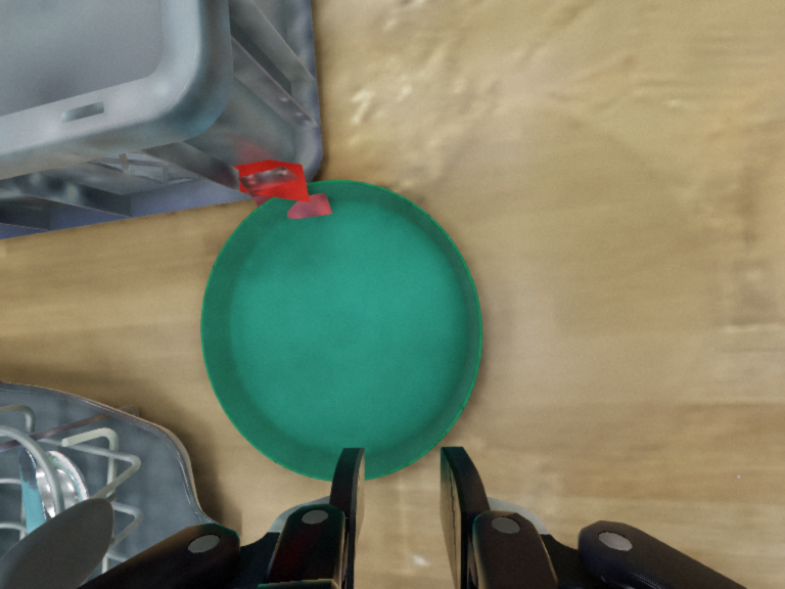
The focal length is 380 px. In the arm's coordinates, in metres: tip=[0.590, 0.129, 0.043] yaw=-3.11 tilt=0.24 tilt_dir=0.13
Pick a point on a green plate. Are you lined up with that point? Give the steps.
Green plate: pixel (333, 322)
Spot straight below the gripper: (443, 387)
Offset right in the picture ≈ -0.073 m
Offset up in the picture ≈ 0.038 m
Picture right, in the arm's axes = (cos(yaw), sin(yaw)) = (cos(-3.11), sin(-3.11)) = (-1.000, -0.032)
Picture up, in the arm's axes = (-sin(yaw), cos(yaw)) = (0.032, -1.000)
Move = offset right * picture right + offset up * picture up = -0.073 * (-1.000, -0.032) + 0.038 * (0.032, -1.000) = (0.074, -0.036) m
Target = tip + move = (0.590, 0.129) + (0.074, -0.036) = (0.664, 0.093) m
Distance to move = sqrt(0.074^2 + (-0.036)^2) = 0.082 m
Lined up (within 0.02 m)? 0.082 >= 0.02, so no
